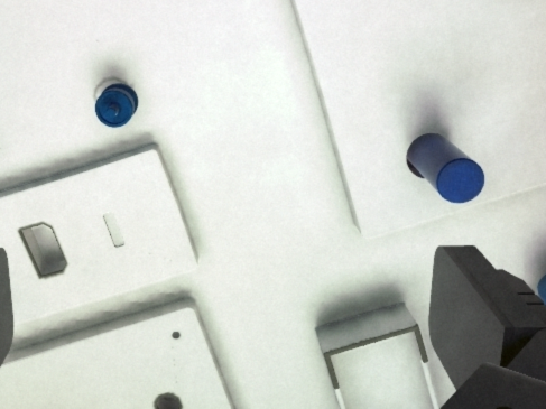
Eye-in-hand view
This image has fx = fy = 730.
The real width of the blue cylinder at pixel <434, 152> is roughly 1.5 cm.
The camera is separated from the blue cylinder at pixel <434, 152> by 24.8 cm.
